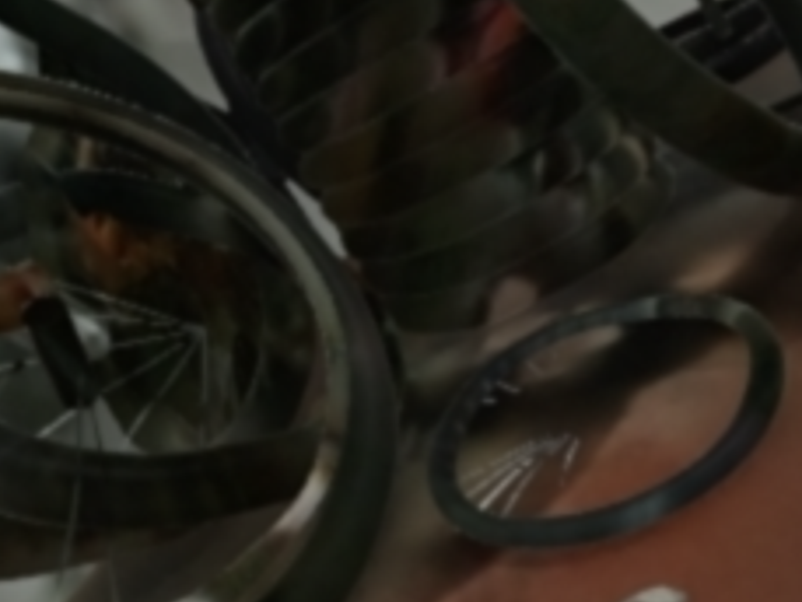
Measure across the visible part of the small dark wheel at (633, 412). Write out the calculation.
Physical size ≈ 28.3 cm
Edges: (427, 481), (784, 362)
Apparent size = sqrt((784 - 427)^2 + (481 - 362)^2) = 376 px
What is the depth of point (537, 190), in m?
0.852
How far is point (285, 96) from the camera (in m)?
0.900
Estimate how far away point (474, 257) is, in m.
0.873
